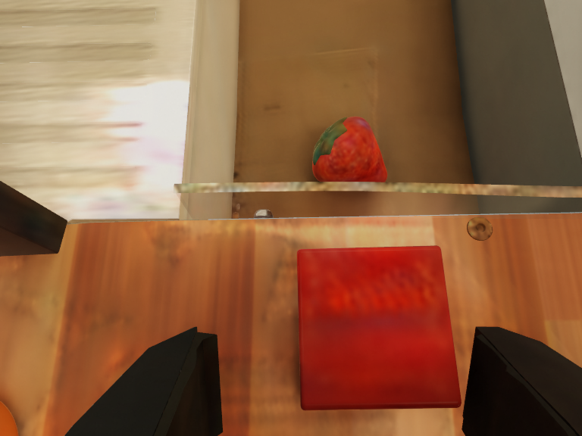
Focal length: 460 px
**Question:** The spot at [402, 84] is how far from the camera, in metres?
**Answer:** 0.30 metres

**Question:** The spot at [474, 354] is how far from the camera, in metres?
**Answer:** 0.09 metres

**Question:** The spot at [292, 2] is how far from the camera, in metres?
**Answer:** 0.32 metres

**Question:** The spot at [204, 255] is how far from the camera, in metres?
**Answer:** 0.15 metres

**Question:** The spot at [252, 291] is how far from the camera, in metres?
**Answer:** 0.15 metres

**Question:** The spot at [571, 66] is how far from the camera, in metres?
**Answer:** 0.19 metres

